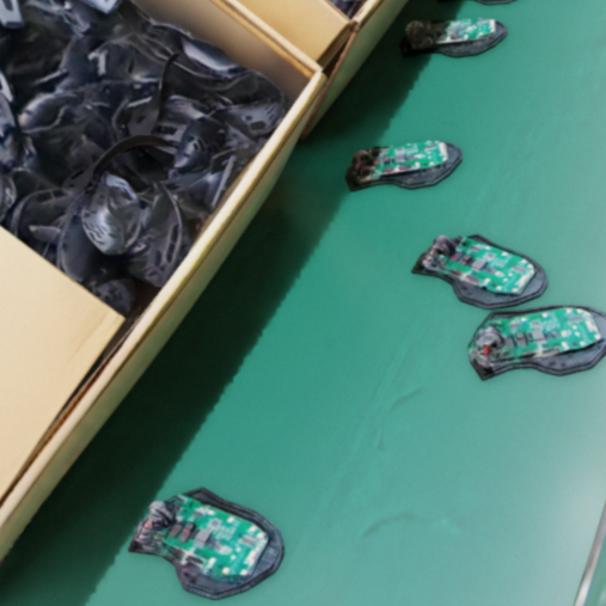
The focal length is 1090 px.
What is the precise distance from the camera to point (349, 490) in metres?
0.785

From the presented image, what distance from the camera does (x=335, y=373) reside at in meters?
0.871

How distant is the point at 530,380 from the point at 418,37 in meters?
0.503

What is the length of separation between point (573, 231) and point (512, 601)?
1.204ft

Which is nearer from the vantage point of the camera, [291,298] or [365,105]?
[291,298]

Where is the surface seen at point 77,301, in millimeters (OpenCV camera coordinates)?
(-150, -1, 717)

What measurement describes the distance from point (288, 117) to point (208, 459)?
284 millimetres

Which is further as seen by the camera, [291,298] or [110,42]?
[291,298]

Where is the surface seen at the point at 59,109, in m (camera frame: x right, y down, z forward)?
(-0.195, -0.155, 0.867)

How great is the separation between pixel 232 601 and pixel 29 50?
0.455m

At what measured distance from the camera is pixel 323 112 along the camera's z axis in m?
1.114

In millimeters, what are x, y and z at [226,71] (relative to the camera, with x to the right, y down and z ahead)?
(-66, -200, 941)

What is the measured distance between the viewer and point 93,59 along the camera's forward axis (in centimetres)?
88.8

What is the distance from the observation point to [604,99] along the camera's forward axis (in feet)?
3.531

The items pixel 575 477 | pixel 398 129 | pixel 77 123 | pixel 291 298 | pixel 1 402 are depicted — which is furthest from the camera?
pixel 398 129

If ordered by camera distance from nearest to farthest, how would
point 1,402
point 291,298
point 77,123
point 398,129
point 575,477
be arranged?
point 1,402, point 575,477, point 77,123, point 291,298, point 398,129

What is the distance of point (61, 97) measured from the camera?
874 millimetres

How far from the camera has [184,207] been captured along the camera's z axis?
0.847 m

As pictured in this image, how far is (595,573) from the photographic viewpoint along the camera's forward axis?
697mm

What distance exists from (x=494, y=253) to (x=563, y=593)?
327mm

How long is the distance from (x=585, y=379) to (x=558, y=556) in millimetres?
158

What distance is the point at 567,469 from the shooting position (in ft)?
2.520

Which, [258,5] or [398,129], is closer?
[258,5]
